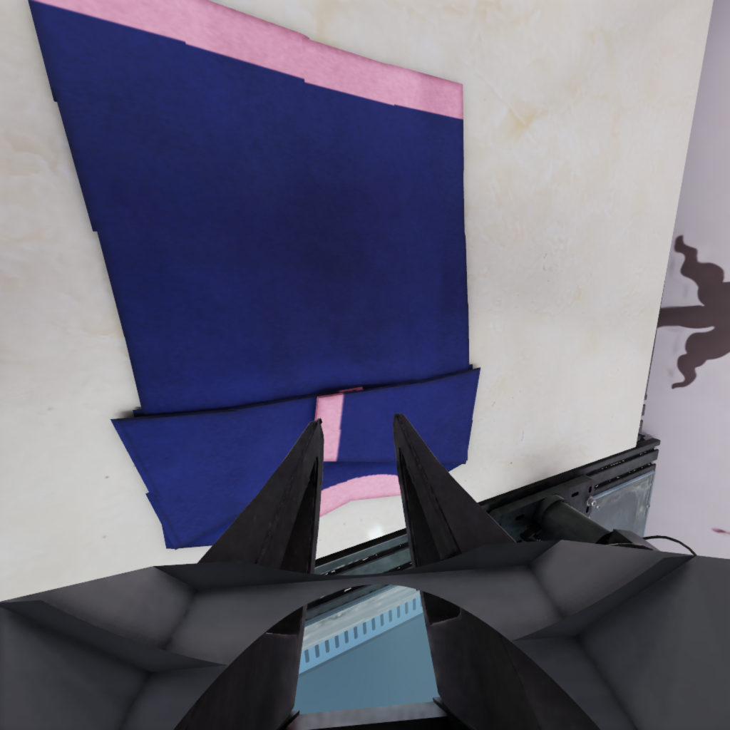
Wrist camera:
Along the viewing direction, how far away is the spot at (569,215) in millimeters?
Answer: 264mm
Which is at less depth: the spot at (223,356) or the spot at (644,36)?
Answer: the spot at (223,356)
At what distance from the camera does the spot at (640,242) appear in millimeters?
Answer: 313mm
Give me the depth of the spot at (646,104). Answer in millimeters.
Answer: 277mm
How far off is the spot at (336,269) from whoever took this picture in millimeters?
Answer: 185mm
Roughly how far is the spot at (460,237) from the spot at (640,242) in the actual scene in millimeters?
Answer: 317mm
